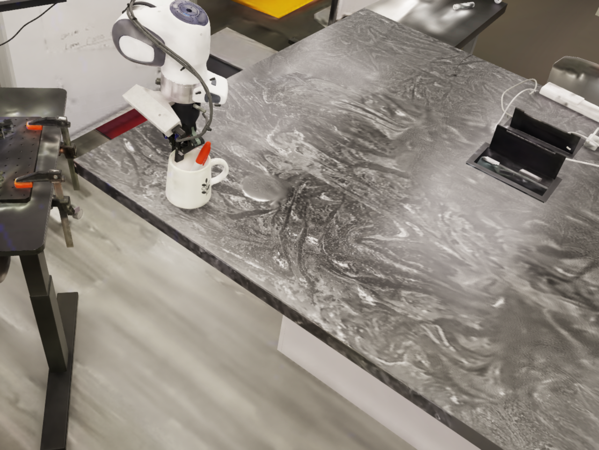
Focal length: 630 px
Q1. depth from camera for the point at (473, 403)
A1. 1.16 m.

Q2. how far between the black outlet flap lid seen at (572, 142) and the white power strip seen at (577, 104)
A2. 0.27 m.

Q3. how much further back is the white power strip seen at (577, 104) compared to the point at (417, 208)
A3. 0.42 m.

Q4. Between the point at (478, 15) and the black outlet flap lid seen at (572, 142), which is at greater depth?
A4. The point at (478, 15).

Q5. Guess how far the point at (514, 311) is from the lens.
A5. 1.34 m.

